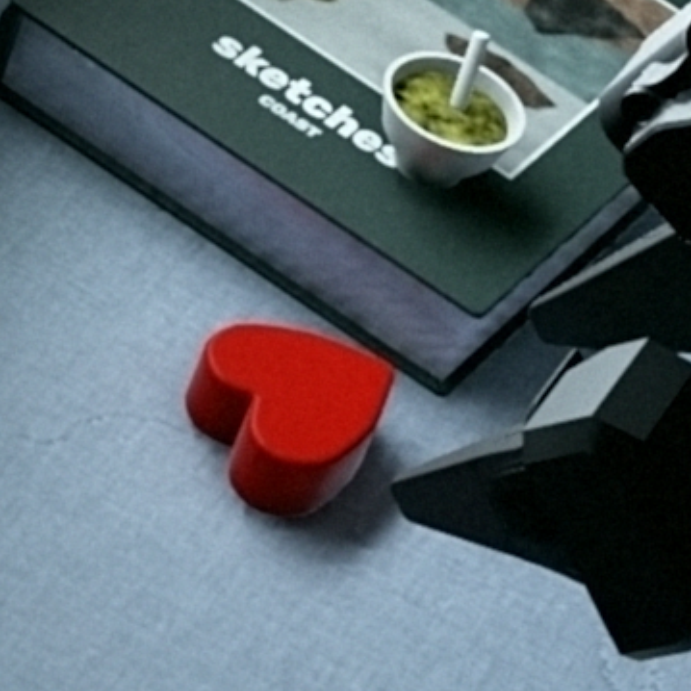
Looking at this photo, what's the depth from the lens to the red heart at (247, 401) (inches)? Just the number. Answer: 43.1
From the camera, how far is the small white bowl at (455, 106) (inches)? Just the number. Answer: 45.5
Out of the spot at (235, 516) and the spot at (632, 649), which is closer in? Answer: spot at (632, 649)
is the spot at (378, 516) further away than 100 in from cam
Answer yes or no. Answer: no
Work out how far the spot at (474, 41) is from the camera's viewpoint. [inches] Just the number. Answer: 45.3
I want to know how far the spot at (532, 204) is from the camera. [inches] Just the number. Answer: 46.0
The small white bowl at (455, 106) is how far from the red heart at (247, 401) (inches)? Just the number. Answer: 4.6
